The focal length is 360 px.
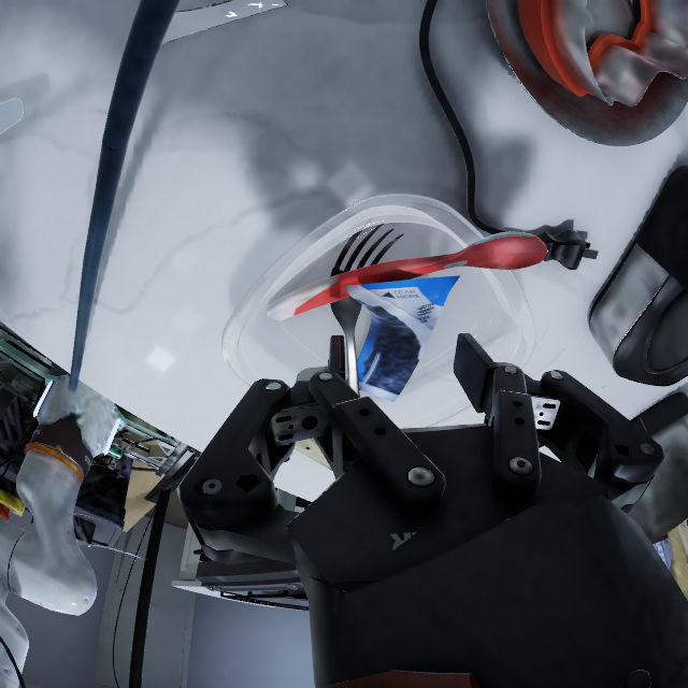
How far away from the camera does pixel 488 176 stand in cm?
16.8

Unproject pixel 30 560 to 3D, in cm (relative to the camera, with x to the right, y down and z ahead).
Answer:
(-43.2, 29.8, 28.9)

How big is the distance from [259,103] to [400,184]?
8.4cm

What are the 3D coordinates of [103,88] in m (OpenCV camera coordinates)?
(-0.127, -0.135, 0.124)

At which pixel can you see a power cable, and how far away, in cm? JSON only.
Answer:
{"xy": [126, 103], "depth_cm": 6.4}

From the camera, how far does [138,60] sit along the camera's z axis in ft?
0.172

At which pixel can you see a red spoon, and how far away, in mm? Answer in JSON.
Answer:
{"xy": [513, 244], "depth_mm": 138}

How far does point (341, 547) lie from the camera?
65mm

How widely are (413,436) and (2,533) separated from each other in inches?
23.35

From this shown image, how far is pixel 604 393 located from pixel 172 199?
0.418 m

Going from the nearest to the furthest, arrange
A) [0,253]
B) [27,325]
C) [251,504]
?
1. [251,504]
2. [0,253]
3. [27,325]

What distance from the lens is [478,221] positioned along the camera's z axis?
0.180 m

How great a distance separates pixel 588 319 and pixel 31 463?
2.366ft

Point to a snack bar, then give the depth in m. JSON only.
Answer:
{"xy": [393, 332], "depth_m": 0.214}

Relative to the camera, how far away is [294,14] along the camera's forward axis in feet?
0.366

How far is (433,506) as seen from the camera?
0.233 ft

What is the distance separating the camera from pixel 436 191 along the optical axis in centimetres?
17.6

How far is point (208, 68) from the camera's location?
0.127 metres

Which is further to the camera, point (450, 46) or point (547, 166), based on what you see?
point (547, 166)

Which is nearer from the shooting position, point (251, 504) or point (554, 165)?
point (251, 504)
